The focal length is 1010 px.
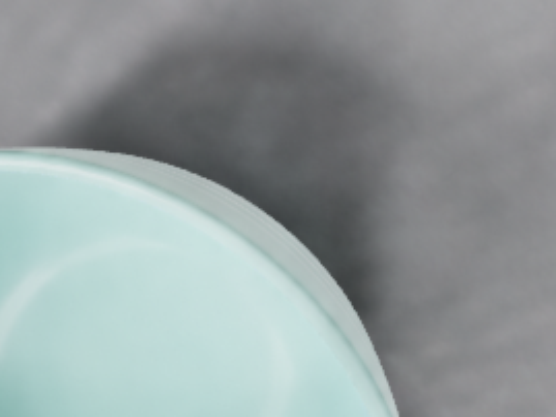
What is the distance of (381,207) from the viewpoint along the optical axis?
0.197 meters

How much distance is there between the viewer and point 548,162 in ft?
0.617

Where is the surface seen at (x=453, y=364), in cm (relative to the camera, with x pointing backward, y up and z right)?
(-20.3, -3.2, 3.6)

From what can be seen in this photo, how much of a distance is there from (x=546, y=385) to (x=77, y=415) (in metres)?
0.098

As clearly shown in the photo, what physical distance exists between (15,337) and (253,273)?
0.055 meters

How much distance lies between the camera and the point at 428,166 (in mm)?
193

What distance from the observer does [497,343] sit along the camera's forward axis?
0.656ft

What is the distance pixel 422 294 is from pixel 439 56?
4.8 cm

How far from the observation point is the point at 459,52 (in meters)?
0.186

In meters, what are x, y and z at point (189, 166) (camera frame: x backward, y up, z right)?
(-0.202, 0.009, -0.018)

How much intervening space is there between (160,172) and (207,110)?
49mm

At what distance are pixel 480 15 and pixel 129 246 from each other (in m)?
0.081

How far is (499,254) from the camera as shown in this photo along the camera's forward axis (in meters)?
0.195

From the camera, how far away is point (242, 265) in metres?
0.194

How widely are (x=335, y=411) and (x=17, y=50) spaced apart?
3.75 inches

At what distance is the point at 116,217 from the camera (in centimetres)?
19.6

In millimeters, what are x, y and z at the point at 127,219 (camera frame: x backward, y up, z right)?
(-196, -2, -29)

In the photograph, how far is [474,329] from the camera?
0.657 ft
